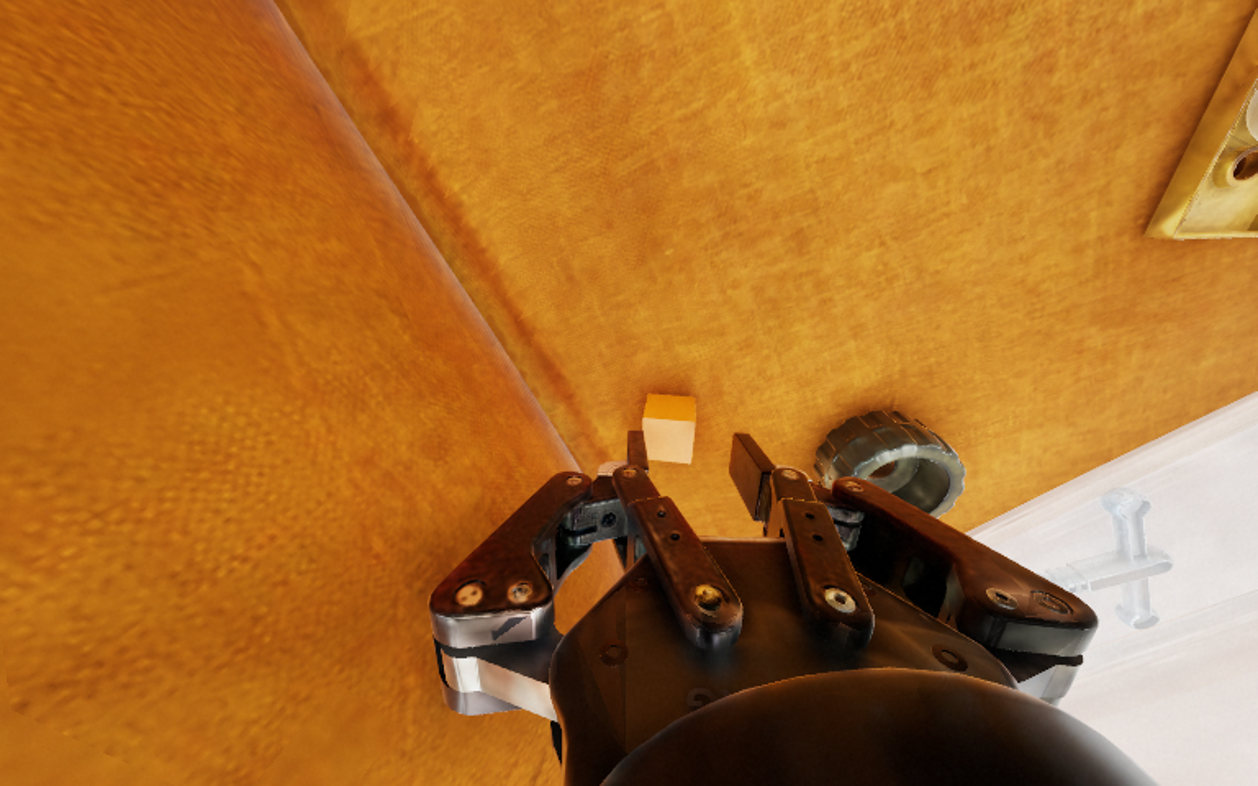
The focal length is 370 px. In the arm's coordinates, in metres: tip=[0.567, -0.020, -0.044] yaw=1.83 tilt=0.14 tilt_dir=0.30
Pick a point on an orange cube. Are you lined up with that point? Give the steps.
Orange cube: pixel (665, 413)
Going straight down, the gripper lands at: (681, 440)
Gap right in the image ~ -0.009 m
Gap up in the image ~ 0.011 m
Image right, in the arm's axes = (cos(yaw), sin(yaw)) = (cos(1.83), sin(1.83)) = (-0.256, 0.967)
Image up, in the arm's axes = (-sin(yaw), cos(yaw)) = (-0.967, -0.256)
Move = gap right * image right + gap up * image up = -0.009 * (-0.256, 0.967) + 0.011 * (-0.967, -0.256) = (-0.008, -0.012) m
Target = tip + move = (0.567, -0.020) + (-0.008, -0.012) = (0.559, -0.032) m
Length of the move = sqrt((-0.008)**2 + (-0.012)**2) = 0.014 m
Lined up (within 0.02 m)? 0.014 < 0.02, so yes
